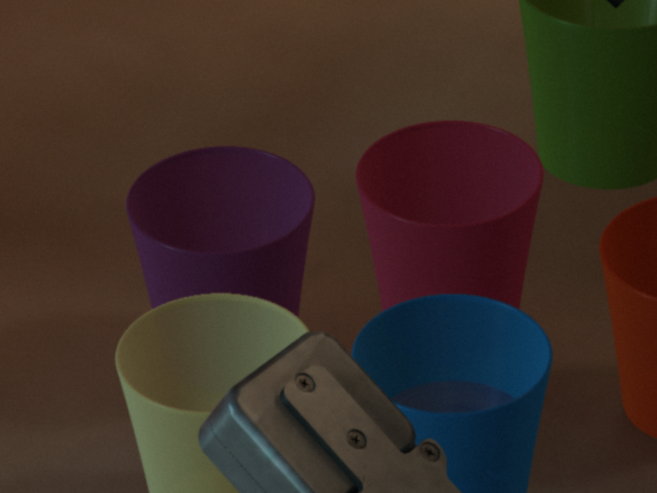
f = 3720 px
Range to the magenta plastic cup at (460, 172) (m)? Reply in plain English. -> Its depth is about 1.586 m.
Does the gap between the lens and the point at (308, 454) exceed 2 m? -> Nope
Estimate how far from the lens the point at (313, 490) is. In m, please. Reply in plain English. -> 0.960 m from the camera.
